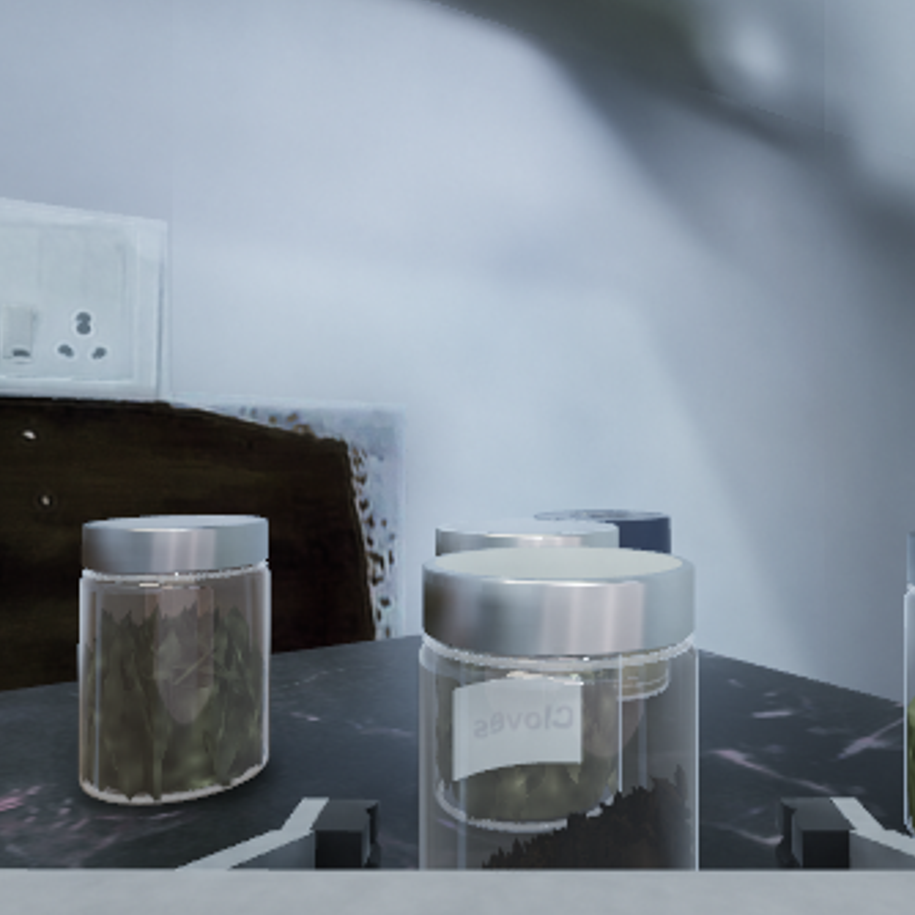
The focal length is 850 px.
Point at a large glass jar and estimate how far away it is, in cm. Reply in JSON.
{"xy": [152, 705], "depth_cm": 35.0}
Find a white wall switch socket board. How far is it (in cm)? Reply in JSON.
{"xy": [50, 278], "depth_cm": 66.9}
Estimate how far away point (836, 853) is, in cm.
14.7
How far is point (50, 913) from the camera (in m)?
0.103
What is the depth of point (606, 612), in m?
0.208
